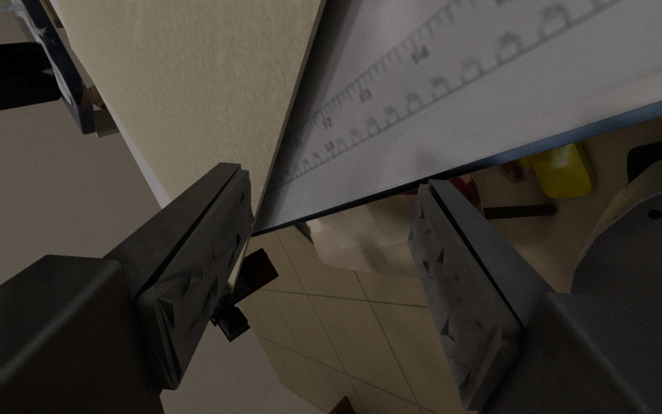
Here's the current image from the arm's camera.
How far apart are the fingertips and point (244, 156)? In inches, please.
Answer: 4.5 in
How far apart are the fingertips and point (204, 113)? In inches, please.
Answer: 5.9 in
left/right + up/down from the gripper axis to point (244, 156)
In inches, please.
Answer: left: 1.9 in, then down: 0.9 in
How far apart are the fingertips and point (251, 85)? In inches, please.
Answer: 3.8 in
